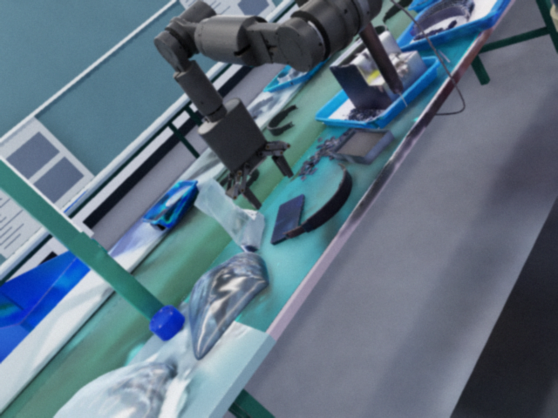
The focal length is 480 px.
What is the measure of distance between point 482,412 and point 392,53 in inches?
40.75

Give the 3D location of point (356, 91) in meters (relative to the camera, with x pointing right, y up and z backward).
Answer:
(0.215, 0.329, -1.347)

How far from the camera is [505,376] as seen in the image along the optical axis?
1.42 metres

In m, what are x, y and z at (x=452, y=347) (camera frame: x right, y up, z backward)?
(0.574, -0.461, -1.601)

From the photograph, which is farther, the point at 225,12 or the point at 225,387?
the point at 225,12

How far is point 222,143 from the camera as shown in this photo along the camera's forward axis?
0.86 meters

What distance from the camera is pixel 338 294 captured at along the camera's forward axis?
7.092ft

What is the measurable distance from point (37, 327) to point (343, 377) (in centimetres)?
113.6

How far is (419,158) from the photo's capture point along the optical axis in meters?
2.60

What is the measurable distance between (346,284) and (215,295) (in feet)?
4.07

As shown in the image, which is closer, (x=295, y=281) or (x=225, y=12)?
(x=295, y=281)

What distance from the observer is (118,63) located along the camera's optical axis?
1345 mm

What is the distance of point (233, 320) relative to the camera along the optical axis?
1.00 metres

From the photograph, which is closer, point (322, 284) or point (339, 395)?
point (339, 395)

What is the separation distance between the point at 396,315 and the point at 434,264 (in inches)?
10.56

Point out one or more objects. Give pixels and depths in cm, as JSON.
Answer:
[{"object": "dark grey tray", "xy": [360, 138], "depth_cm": 124.3}, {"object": "blue tray", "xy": [342, 108], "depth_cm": 151.1}, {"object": "dark rectangular slab", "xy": [289, 220], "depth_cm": 116.0}]

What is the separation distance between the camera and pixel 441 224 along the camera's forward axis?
2.09 metres

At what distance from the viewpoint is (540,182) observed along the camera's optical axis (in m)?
1.92
